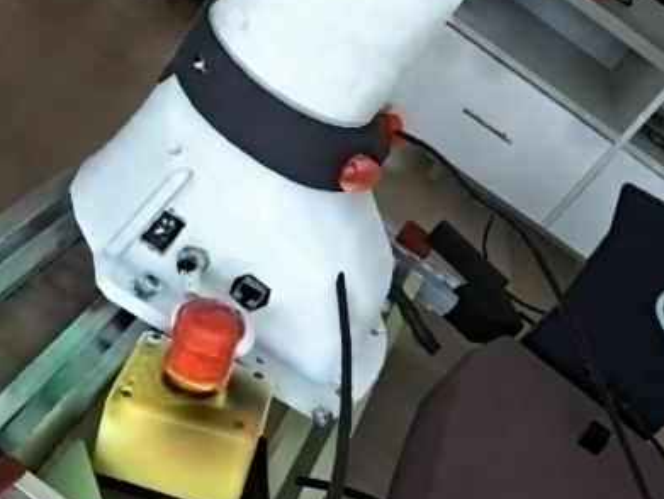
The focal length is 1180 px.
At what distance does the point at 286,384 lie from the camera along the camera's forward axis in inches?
26.44

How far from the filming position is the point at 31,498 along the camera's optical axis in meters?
0.539

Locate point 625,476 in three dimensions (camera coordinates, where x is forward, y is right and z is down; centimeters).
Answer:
(81.7, 20.3, 15.6)

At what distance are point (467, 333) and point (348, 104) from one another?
1.191 feet

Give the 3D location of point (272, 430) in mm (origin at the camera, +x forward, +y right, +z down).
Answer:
(724, -36, 111)

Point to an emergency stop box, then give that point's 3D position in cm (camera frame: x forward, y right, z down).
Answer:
(160, 401), at (58.8, -8.5, 7.6)

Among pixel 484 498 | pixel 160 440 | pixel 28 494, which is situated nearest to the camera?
pixel 28 494

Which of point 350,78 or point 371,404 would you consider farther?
point 371,404

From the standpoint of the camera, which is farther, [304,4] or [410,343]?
[410,343]

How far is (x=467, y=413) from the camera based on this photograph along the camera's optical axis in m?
0.752

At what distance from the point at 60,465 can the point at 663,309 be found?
480mm

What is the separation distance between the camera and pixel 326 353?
680mm

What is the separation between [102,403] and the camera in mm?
657

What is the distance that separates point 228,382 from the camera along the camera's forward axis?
24.21 inches

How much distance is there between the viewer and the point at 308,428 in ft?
2.297

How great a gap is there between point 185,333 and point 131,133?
145mm

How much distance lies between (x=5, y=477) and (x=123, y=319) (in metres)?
0.176

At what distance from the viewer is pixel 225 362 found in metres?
0.598
